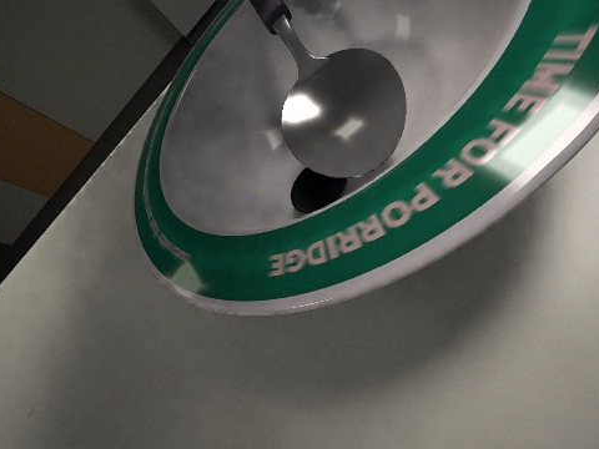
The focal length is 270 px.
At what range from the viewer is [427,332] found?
80 mm

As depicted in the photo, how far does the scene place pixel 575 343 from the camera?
6.3 cm

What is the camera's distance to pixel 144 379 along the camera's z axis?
14.1 centimetres

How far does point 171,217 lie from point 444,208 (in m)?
0.080

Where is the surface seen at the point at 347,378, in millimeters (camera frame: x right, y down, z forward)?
(16, 50, 88)

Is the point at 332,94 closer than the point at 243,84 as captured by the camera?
Yes

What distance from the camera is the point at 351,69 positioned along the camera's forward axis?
0.101 metres

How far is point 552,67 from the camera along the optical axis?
0.042 metres

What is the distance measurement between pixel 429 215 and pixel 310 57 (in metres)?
0.090

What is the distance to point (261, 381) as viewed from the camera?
10.4cm

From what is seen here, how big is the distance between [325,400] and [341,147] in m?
0.084

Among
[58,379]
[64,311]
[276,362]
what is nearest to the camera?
[276,362]

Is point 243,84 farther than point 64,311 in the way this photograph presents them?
No

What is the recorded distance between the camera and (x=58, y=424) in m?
0.168

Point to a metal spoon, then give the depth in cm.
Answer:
[325,129], 10.2 cm

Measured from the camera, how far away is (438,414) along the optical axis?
0.235 feet

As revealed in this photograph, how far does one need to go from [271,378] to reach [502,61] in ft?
0.367

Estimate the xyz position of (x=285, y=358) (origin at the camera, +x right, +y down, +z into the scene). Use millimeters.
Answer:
(-5, 50, 102)
